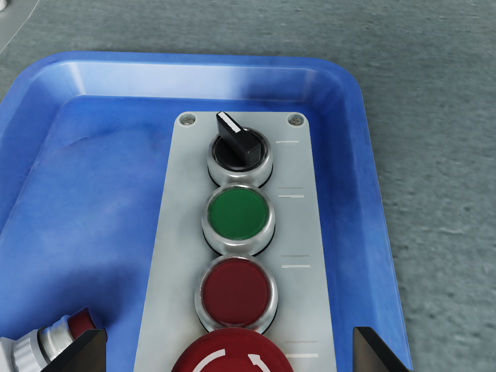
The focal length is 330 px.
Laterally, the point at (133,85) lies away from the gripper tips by 85 mm to the left.
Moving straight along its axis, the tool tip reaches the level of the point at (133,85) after 138 mm.
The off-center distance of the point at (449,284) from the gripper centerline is 125 mm to the right.
